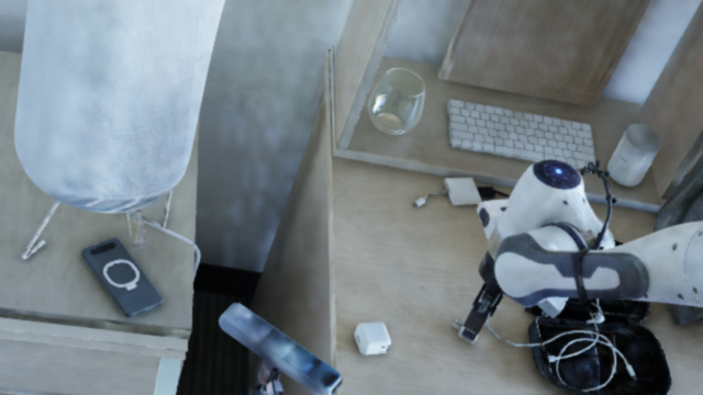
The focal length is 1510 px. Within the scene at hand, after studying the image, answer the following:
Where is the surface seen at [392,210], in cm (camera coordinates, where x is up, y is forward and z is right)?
(-2.1, 253.1, 6.9)

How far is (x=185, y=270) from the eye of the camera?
93.15 inches

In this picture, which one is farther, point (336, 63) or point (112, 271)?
point (336, 63)

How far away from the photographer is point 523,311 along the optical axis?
96.67 inches

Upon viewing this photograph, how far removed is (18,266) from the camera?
229.3cm

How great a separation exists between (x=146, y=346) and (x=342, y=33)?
719 millimetres

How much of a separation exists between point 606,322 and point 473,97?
0.515m

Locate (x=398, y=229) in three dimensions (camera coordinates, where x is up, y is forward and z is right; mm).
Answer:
(-54, 2504, 77)

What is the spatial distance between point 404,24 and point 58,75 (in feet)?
2.722

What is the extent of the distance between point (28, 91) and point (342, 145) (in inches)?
23.44

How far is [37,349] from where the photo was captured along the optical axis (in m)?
2.282

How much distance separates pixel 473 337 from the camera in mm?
2329

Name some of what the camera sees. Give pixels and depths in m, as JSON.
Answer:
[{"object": "white keyboard", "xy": [464, 131], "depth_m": 2.676}, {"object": "white charging cable", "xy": [555, 358], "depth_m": 2.376}, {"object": "white paper floor lamp", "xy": [140, 130], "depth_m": 2.154}, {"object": "white adapter", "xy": [462, 190], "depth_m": 2.593}, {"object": "drinking glass", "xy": [399, 110], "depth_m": 2.563}, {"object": "white jar", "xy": [629, 148], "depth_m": 2.647}]

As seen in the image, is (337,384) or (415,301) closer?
(337,384)

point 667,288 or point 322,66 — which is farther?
point 322,66

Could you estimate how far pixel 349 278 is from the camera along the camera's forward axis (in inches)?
94.60

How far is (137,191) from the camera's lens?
7.387ft

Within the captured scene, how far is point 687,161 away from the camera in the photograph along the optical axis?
2630 mm
